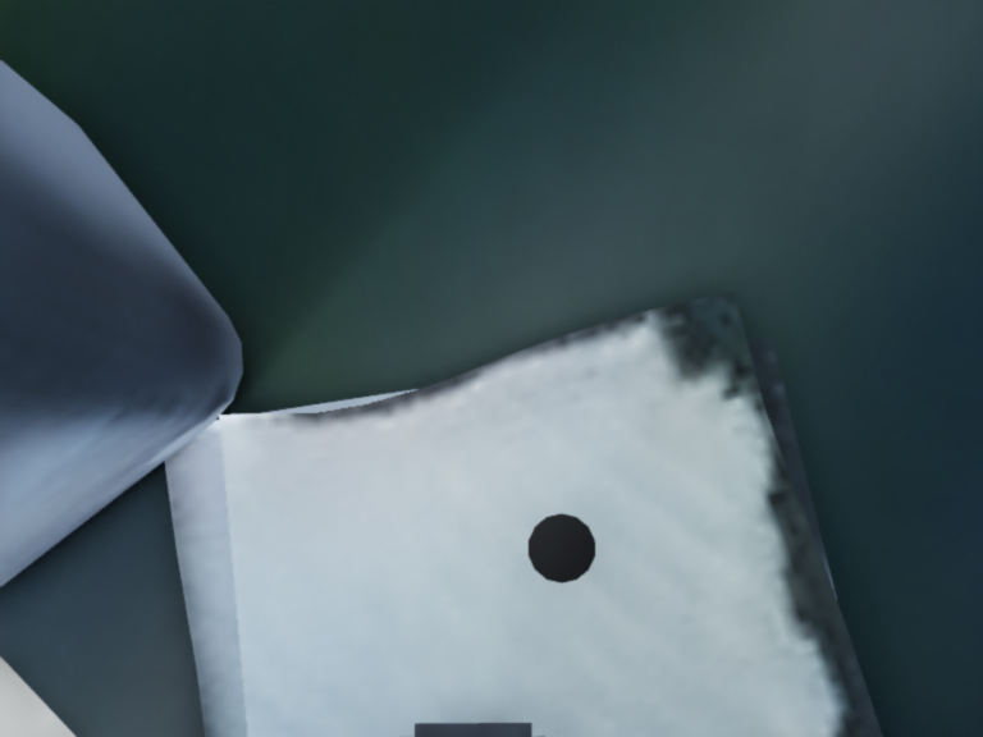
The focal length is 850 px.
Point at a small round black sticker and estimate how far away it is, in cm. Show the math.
Location: (568, 544)
Edge pixels: (561, 513), (561, 583)
Span in pixels = 583 − 513 = 70 px
Real span ≈ 1.0 cm
Distance from the camera = focal length × real span / span in pixels = 850 × 1.0 / 70 = 12.1 cm
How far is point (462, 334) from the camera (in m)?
0.135
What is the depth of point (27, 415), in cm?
7.6
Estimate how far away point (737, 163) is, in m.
0.139
